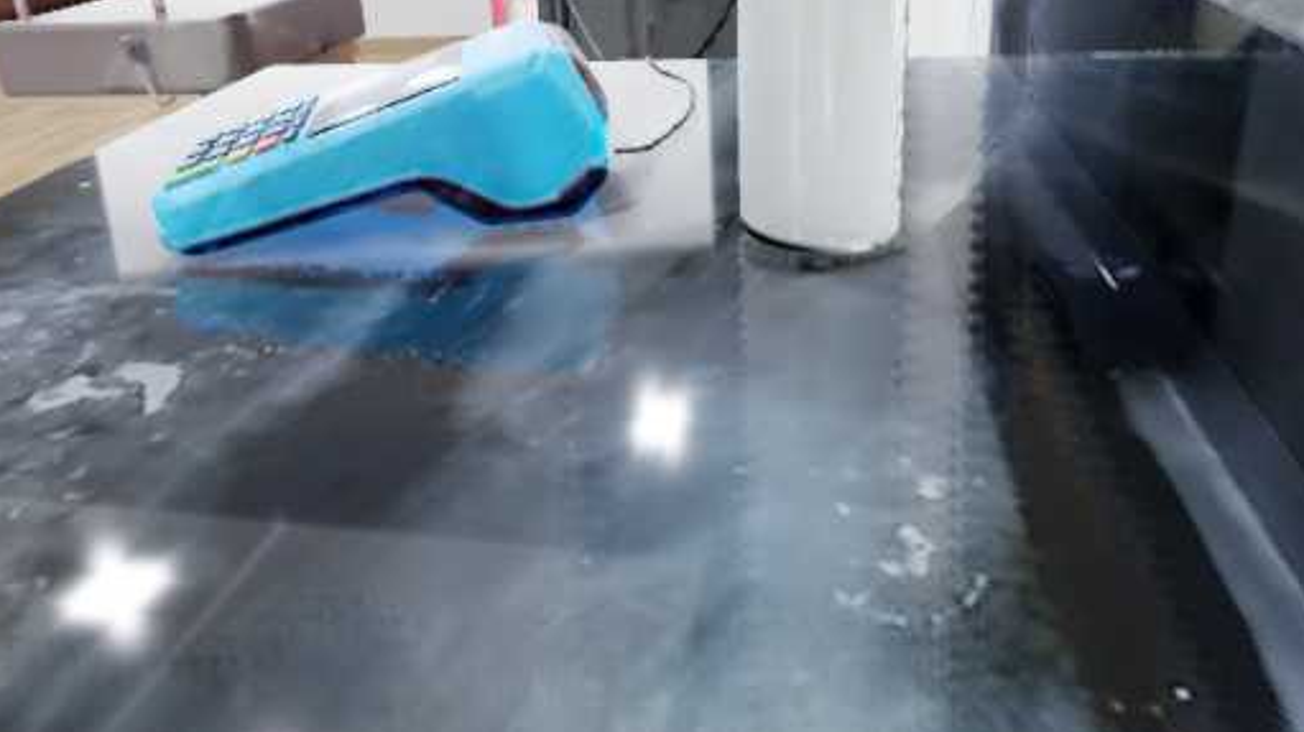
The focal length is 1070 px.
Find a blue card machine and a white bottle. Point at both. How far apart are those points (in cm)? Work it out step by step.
Blue card machine: at (521, 108), depth ~ 37.7 cm
White bottle: at (802, 146), depth ~ 33.9 cm
Gap across the image ~ 9.6 cm
Depth gap = 37.7 - 33.9 = 3.8 cm
Total distance = sqrt(gap across the image**2 + depth gap**2) = sqrt(9.6**2 + 3.8**2) = 10.3 cm
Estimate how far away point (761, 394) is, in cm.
27.5
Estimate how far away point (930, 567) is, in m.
0.21
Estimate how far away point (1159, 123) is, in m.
0.33
